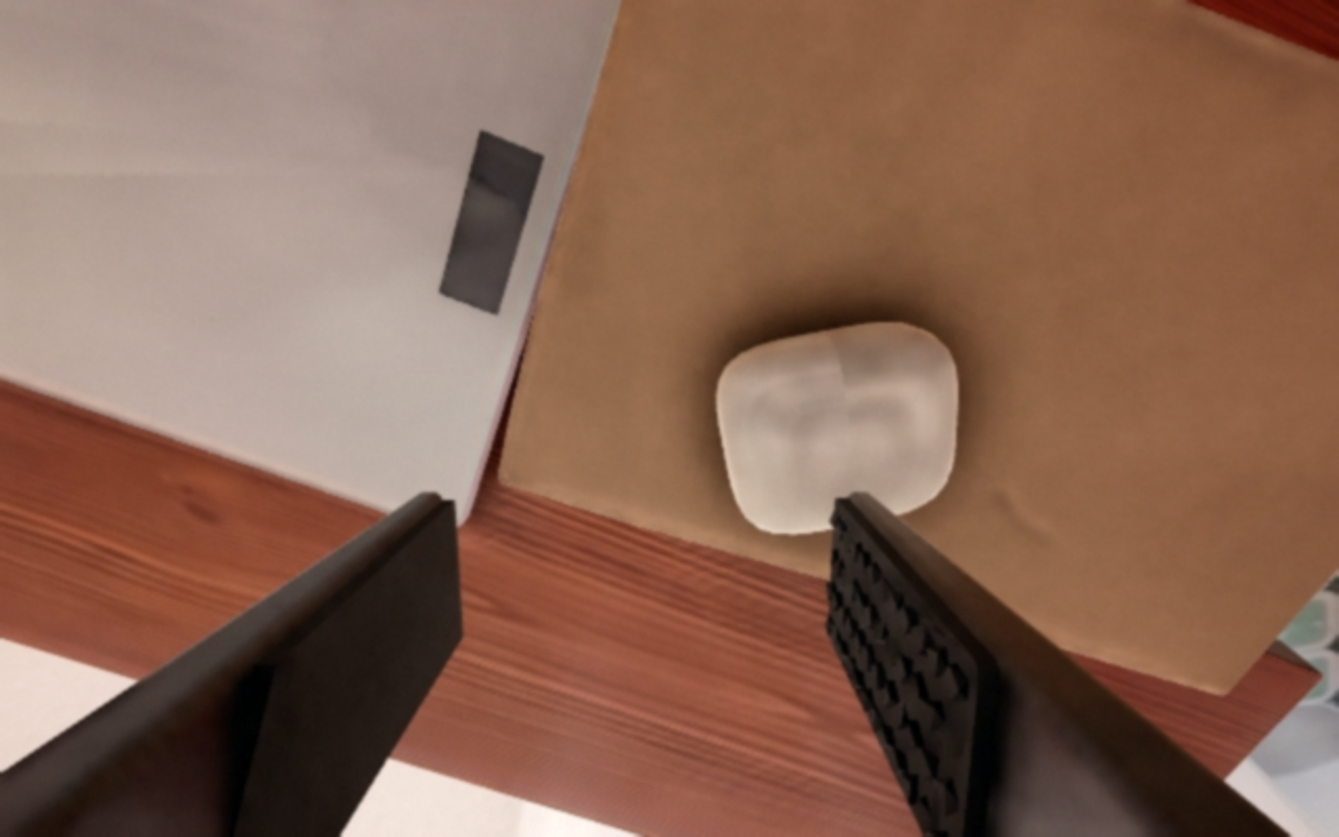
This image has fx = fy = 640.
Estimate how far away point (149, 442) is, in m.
0.29
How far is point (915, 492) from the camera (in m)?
0.14
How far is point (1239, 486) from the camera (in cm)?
15.5
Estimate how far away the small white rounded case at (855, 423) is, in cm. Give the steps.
True size ≈ 4.8 cm
Endpoints: (724, 450), (957, 403)
Size in the image = √((957 − 724)² + (450 − 403)²) = 238 px
Depth = focal length × true size / size in the image = 640 × 4.8 / 238 = 12.9 cm
